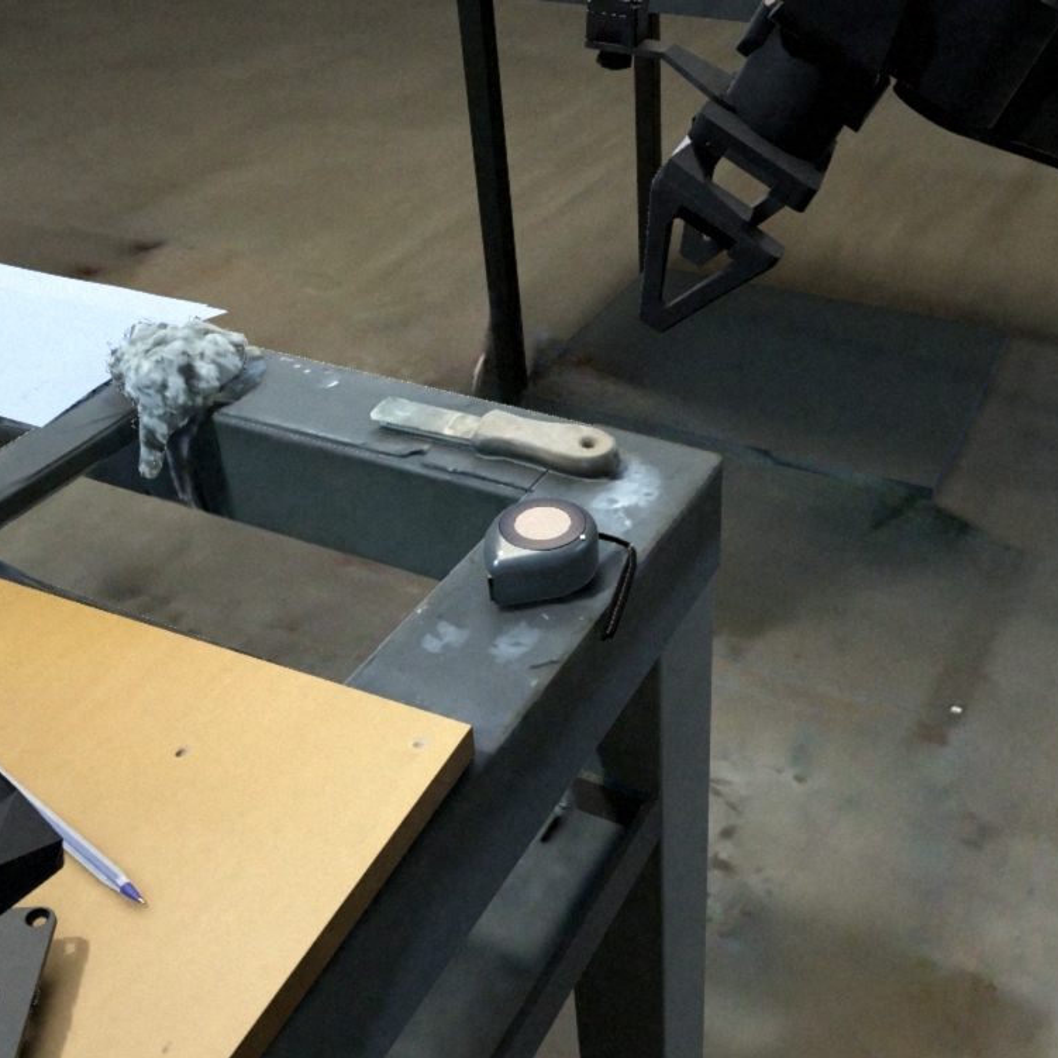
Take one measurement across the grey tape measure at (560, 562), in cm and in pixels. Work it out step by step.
Actual span ≈ 8.9 cm
Edge pixels: (484, 536), (630, 586)
Apparent span = √((630 - 484)² + (586 - 536)²) = 154 px
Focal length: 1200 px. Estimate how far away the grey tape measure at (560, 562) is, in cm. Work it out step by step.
Depth = focal length · actual span / apparent span = 1200 · 8.9 / 154 = 69.4 cm
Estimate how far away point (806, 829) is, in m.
1.728
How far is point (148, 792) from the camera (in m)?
0.555
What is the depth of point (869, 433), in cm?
252.4
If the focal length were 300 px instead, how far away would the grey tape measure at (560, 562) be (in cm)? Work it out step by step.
Depth = focal length · actual span / apparent span = 300 · 8.9 / 154 = 17.3 cm
